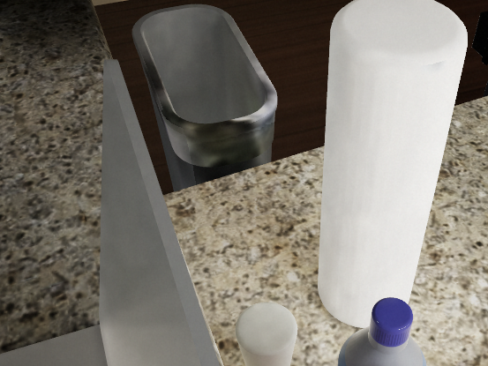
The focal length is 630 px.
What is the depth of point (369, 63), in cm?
36.7
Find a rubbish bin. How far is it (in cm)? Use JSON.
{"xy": [215, 119], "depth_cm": 124.7}
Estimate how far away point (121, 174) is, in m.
0.266
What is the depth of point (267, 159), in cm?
97.6
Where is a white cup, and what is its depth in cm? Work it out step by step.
Pixel: (276, 342)
Edge pixels: (240, 352), (297, 333)
Apparent span = √((297 − 240)² + (352 − 333)²) = 60 px
Physical span ≈ 4.8 cm
Distance from the camera = focal length × physical span / apparent span = 630 × 4.8 / 60 = 50.4 cm
